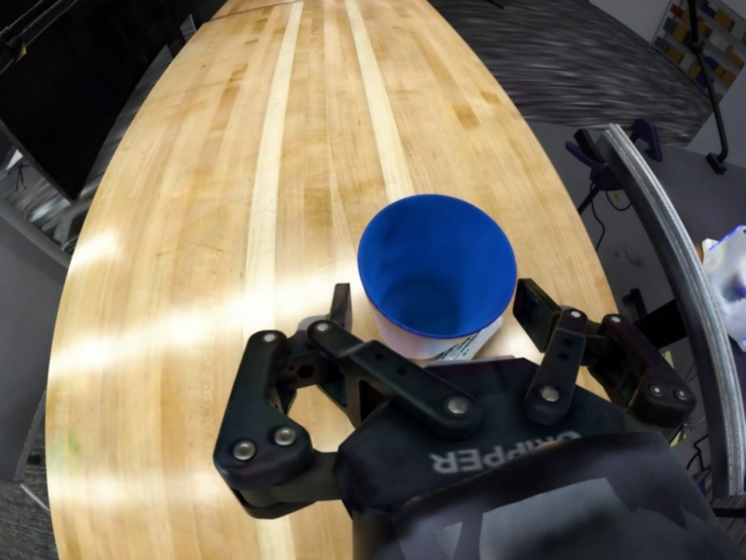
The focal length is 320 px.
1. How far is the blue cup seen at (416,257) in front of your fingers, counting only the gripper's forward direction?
5.8 centimeters
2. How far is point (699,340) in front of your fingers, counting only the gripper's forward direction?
5.6 centimeters
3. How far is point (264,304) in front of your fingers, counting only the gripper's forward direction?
6.9 centimeters
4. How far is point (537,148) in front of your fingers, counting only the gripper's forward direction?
21.3 centimeters
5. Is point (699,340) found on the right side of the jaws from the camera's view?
Yes
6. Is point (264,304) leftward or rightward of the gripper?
Left
